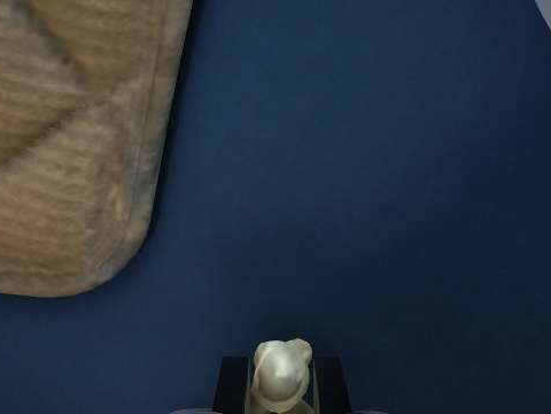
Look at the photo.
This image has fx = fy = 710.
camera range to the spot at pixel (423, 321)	0.207 m
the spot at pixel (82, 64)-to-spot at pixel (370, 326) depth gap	0.037 m
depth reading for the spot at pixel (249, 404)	0.185 m
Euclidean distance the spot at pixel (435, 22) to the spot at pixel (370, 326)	0.087 m
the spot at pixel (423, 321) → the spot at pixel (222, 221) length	0.065 m
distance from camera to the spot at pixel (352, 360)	0.213 m
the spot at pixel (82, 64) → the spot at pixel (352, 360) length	0.114 m
